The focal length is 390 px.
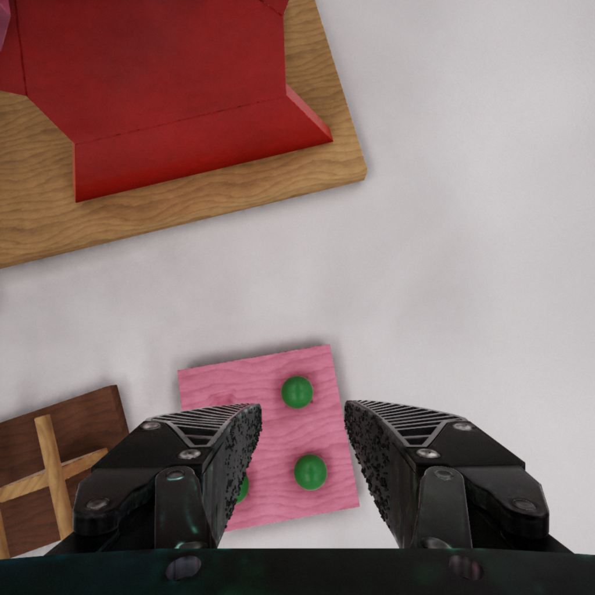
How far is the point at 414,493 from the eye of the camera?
0.284ft

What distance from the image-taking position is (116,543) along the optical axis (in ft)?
0.22

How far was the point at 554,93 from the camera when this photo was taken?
26.7 cm

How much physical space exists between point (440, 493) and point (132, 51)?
172 millimetres

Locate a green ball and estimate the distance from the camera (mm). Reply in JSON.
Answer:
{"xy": [301, 393], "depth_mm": 209}

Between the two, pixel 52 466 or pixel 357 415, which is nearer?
pixel 357 415

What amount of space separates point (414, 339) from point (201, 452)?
0.570 ft

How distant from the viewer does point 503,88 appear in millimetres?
267

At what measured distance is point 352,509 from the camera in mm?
222

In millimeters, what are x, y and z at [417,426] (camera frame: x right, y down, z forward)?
(34, 37, 111)

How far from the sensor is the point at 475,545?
68 mm

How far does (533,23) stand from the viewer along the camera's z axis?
0.28 m

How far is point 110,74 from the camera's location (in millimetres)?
154

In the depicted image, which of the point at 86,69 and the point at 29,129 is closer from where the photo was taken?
the point at 86,69

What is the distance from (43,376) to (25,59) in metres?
0.17

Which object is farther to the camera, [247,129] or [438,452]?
[247,129]

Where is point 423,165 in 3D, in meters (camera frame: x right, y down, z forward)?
(0.082, -0.086, 0.258)

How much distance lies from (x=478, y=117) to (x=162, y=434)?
273mm
